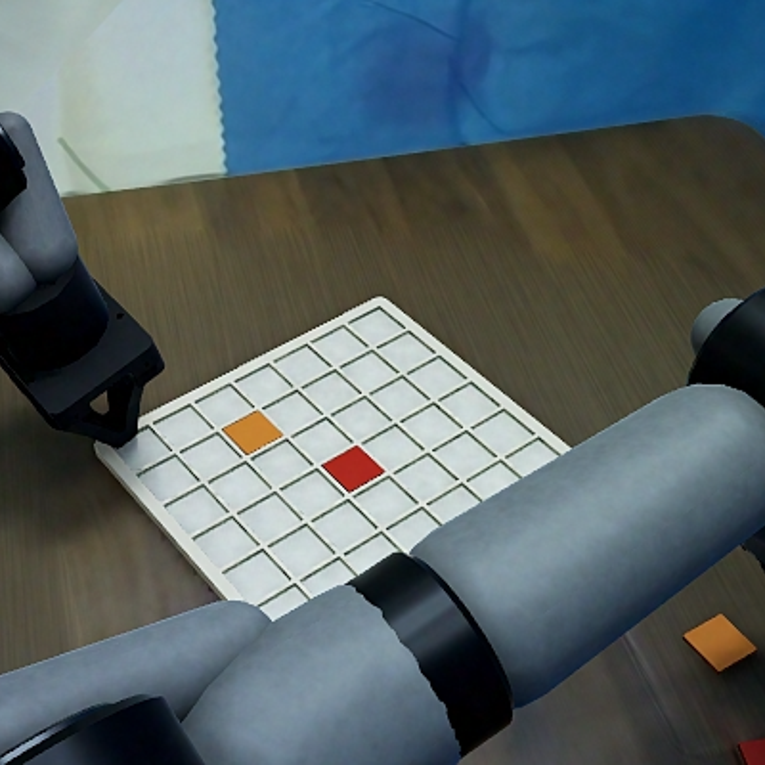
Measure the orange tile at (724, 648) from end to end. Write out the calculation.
True size ≈ 2.6 cm
Edges: (700, 625), (738, 662)
Size in pixels = √((738 - 700)² + (662 - 625)²) = 53 px
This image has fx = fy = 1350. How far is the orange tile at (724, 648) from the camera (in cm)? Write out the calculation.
Depth = focal length · true size / size in pixels = 1350 · 2.6 / 53 = 66.2 cm
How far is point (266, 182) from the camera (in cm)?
98.5
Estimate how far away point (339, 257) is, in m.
0.919
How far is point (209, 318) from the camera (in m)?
0.877
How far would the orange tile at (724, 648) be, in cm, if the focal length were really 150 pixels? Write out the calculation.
Depth = focal length · true size / size in pixels = 150 · 2.6 / 53 = 7.4 cm
